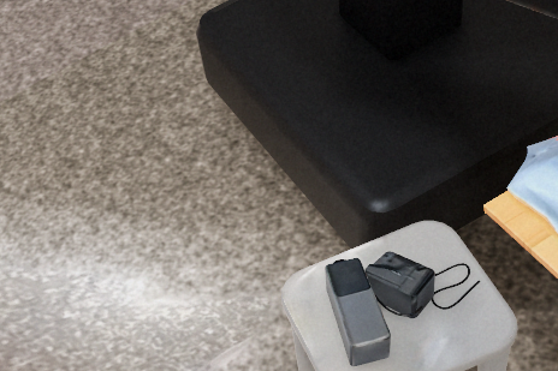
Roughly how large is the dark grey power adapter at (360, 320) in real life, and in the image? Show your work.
Actual span ~ 13.9 cm
Edge pixels: (342, 260), (373, 361)
Apparent span = sqrt((373 - 342)**2 + (361 - 260)**2) = 106 px
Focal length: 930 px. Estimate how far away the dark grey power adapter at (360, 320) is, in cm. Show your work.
Distance from the camera = focal length * actual span / apparent span = 930 * 13.9 / 106 = 122.0 cm
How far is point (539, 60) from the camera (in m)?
1.506
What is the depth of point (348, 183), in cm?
145.4
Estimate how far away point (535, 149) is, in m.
1.108
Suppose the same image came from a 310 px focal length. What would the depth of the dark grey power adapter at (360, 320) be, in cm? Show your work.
Distance from the camera = focal length * actual span / apparent span = 310 * 13.9 / 106 = 40.7 cm
